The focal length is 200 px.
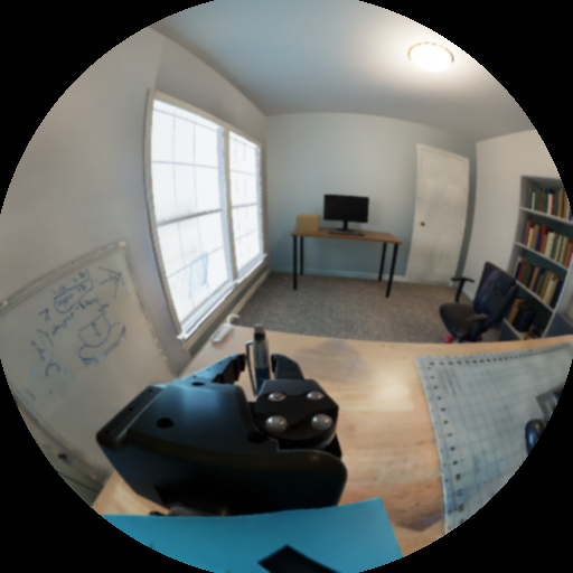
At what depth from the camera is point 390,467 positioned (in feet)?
0.544

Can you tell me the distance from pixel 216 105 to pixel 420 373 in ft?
6.843

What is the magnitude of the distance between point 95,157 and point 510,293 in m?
2.382

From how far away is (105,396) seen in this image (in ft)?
1.897

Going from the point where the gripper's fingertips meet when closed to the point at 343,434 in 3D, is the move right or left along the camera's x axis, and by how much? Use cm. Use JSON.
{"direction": "right", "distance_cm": 8.9}

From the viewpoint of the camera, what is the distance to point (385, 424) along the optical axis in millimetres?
229

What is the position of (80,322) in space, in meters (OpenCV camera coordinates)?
(-0.839, 0.148, 0.511)

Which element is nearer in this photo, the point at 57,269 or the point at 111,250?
the point at 57,269

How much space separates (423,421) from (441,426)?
0.112ft

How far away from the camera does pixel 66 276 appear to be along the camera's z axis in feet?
1.475

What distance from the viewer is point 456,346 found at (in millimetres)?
352

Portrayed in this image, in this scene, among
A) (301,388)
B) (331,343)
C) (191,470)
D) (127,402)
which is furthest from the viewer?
(127,402)

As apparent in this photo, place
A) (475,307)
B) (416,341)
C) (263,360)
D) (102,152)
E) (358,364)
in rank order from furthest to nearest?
(416,341), (475,307), (102,152), (358,364), (263,360)

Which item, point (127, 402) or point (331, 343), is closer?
point (331, 343)

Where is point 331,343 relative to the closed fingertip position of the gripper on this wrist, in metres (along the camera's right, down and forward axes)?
(0.105, 0.074, 0.288)

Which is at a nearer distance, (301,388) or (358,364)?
(301,388)

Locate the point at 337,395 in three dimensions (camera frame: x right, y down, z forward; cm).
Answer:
(8.3, 17.8, 29.2)

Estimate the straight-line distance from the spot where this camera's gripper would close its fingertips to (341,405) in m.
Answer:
0.225

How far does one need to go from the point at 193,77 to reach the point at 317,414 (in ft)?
6.043

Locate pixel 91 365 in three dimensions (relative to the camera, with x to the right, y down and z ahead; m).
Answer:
(-0.843, 0.340, 0.539)

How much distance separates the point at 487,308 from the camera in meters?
1.022

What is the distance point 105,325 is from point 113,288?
0.569 ft

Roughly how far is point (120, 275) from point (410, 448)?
1134 mm

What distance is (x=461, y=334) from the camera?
96.5cm

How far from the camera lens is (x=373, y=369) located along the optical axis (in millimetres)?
335

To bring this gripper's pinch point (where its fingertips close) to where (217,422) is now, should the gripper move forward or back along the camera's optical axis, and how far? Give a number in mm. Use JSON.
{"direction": "back", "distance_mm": 90}

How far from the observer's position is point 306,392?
0.049m
